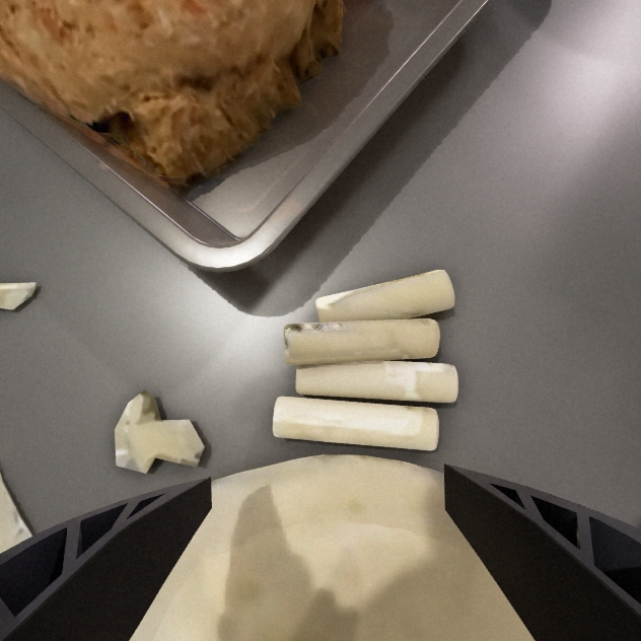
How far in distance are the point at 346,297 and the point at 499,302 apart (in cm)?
8.7

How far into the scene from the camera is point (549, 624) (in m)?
0.066

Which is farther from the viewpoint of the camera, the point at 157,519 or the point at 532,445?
the point at 532,445

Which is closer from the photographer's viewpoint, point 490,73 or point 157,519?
point 157,519

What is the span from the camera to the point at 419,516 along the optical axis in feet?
0.449

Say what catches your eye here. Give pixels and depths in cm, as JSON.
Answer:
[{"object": "cream angular scrap", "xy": [151, 433], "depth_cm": 16.8}, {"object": "cream cylinder", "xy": [302, 336], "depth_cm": 15.2}, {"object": "steel tray", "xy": [369, 88], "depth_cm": 20.4}]

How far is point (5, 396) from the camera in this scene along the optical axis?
0.608ft

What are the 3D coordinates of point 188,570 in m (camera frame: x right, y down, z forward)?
(-0.056, 0.106, 0.137)

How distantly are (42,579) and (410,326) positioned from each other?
0.149 metres

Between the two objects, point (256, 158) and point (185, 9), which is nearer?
point (185, 9)

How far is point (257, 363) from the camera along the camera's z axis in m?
0.182

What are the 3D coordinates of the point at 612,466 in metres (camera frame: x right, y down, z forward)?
(0.148, 0.074, 0.165)

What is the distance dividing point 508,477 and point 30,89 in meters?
0.306

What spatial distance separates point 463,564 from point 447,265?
142 mm

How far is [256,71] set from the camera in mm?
171

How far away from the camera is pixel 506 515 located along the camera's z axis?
0.079 metres

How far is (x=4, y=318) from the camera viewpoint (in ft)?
0.632

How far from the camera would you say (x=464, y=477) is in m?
0.098
